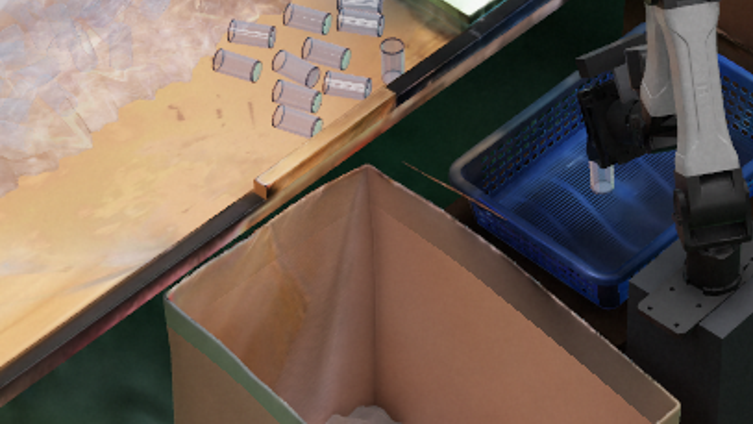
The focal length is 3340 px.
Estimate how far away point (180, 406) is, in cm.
406.3
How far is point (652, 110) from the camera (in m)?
3.922
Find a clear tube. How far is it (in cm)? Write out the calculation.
Location: (357, 19)
Edges: (337, 18), (384, 26)
Size in the image = √((384 - 337)² + (26 - 18)²) = 48 px
Actual size ≈ 6.1 cm
Depth = focal length × actual size / size in the image = 3340 × 6.1 / 48 = 424.5 cm
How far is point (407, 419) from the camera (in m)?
4.371
